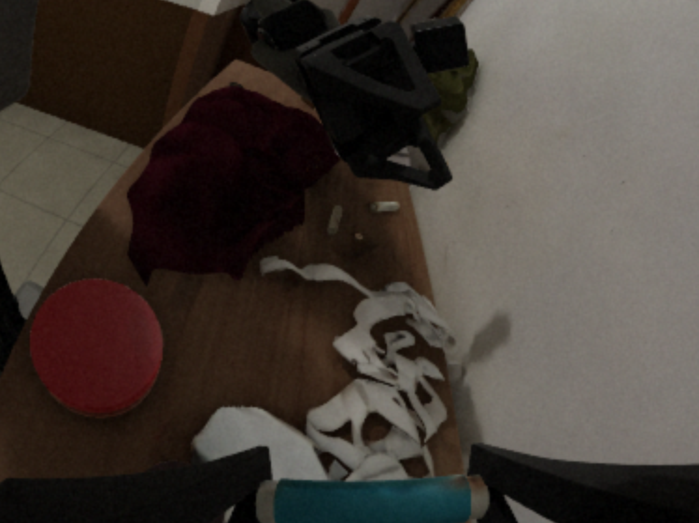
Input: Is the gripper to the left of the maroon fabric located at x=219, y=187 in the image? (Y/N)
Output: N
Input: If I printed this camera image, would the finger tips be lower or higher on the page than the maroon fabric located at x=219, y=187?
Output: In the camera image, the finger tips appear lower than the maroon fabric located at x=219, y=187.
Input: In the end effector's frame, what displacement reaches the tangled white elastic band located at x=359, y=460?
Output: Move the gripper 0.003 meters left, 0.115 meters down and 0.174 meters forward.
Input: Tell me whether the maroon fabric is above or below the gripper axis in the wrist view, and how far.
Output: It's 0.134 meters up.
